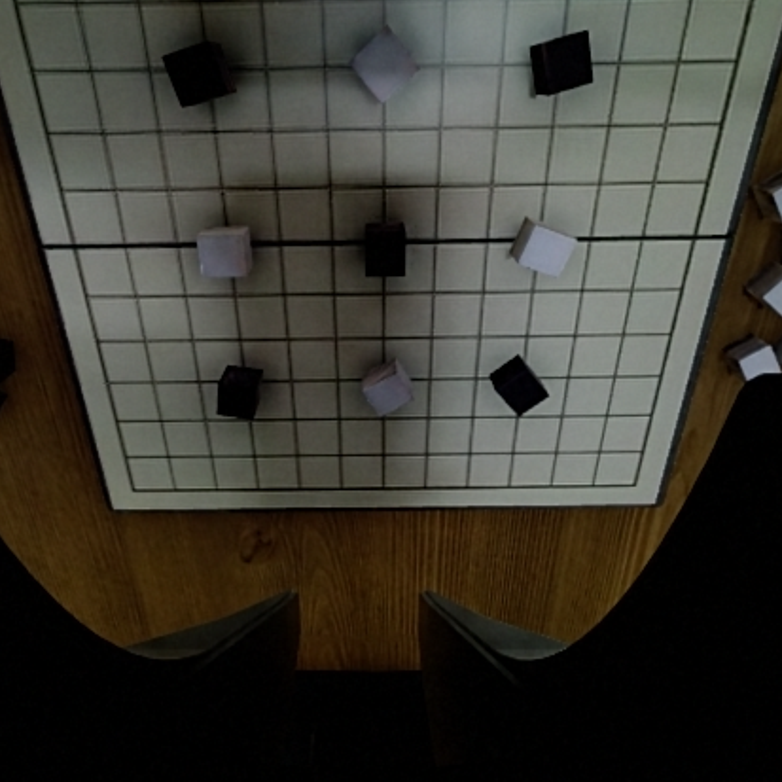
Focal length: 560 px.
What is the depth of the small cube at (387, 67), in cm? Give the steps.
Real span ≈ 1.1 cm
Opposite edges: (366, 45), (403, 84)
Span in the image = √((403 - 366)² + (84 - 45)²) = 54 px
Distance = focal length · real span / span in the image = 560 · 1.1 / 54 = 11.4 cm
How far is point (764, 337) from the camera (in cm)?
18.1
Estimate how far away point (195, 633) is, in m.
0.07
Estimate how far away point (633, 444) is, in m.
0.18
